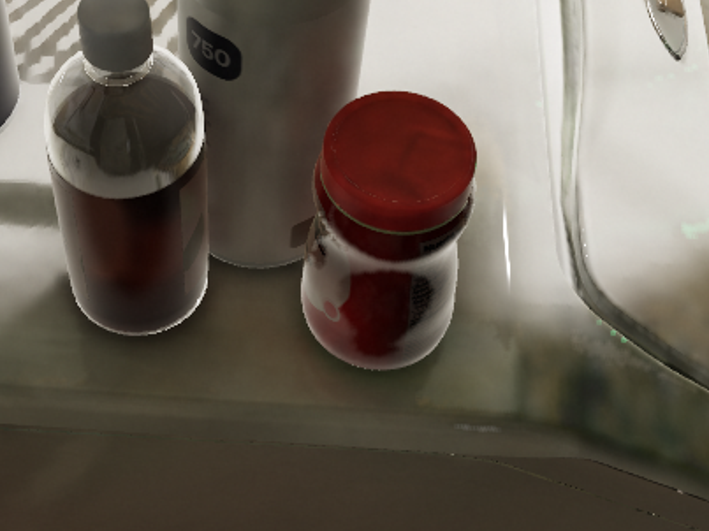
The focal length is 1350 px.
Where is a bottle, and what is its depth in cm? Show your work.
Location: (132, 164)
Edge pixels: (54, 198), (207, 184)
Span in pixels = √((207 - 54)² + (198 - 184)²) = 154 px
Real span ≈ 6.6 cm
Depth = focal length · real span / span in pixels = 1350 · 6.6 / 154 = 57.9 cm
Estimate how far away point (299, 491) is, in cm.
69.1
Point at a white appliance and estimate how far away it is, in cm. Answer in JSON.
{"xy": [683, 298], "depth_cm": 72.0}
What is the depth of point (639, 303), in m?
0.698
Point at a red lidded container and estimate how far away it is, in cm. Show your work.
Location: (389, 317)
Edge pixels: (304, 253), (457, 279)
Span in pixels = √((457 - 304)² + (279 - 253)²) = 155 px
Real span ≈ 6.9 cm
Depth = focal length · real span / span in pixels = 1350 · 6.9 / 155 = 60.1 cm
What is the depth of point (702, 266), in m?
0.743
